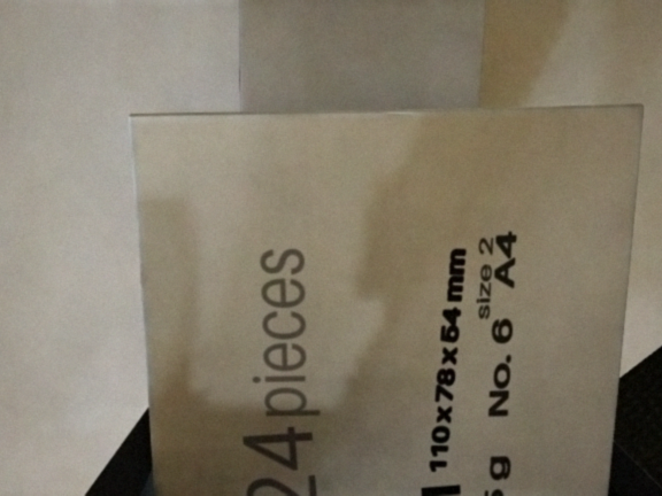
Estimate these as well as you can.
For the surface at (112,195) and the surface at (506,351), which is farther from the camera?
The surface at (112,195)

Between the surface at (589,287) and the surface at (431,204), how far is it?
2.9 centimeters

How far does the surface at (306,342) lie from the point of view of this shot?
8.9 centimeters

How much further from the lens than the surface at (431,204) is the surface at (225,63)?
18.3 centimeters

depth of the surface at (589,287)
9.0 centimeters

Can you measure the surface at (225,63) to the surface at (306,342)?
21.4 centimeters

